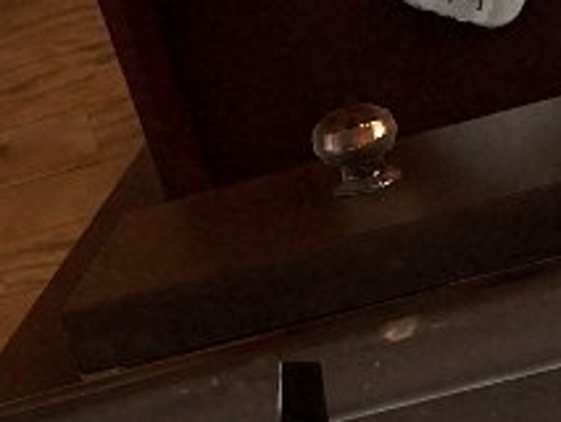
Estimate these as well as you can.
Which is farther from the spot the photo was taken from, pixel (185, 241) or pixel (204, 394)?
pixel (185, 241)
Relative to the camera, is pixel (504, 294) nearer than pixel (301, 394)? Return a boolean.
false
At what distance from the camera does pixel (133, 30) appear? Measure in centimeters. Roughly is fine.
39
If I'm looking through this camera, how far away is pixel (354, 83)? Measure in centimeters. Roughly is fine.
46
